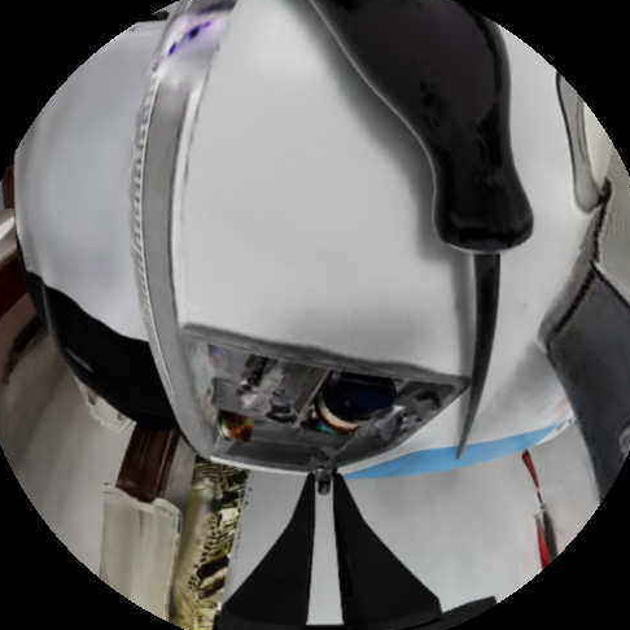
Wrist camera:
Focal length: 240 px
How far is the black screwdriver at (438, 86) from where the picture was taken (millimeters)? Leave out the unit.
14

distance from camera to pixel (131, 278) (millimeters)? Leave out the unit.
181

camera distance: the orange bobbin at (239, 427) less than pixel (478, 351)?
no

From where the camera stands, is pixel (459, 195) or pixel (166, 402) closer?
pixel (459, 195)

